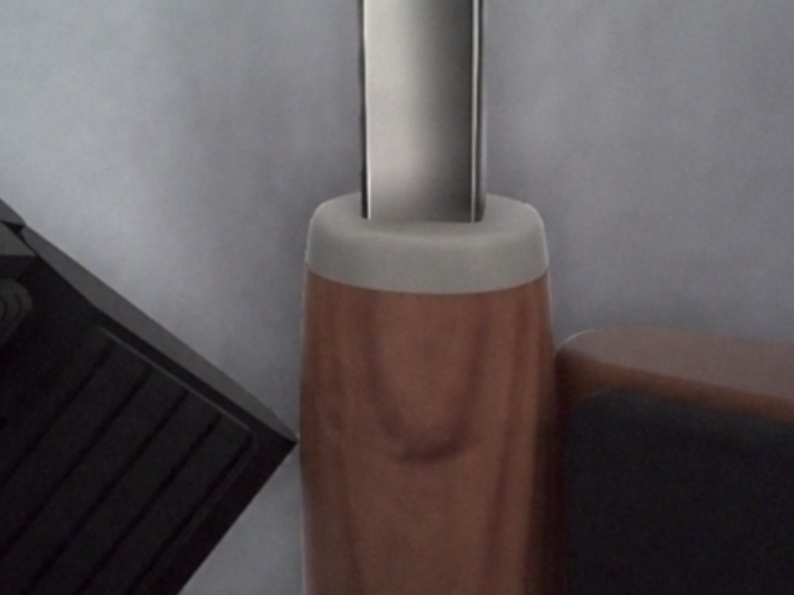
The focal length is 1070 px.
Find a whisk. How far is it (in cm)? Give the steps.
Location: (430, 499)
Endpoints: (308, 235), (545, 235)
Size in the image = 545 - 308 = 237 px
True size ≈ 1.8 cm
Distance from the camera = focal length · true size / size in the image = 1070 · 1.8 / 237 = 8.1 cm
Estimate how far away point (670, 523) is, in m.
0.07
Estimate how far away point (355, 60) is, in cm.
11.3
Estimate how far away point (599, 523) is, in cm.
7.8
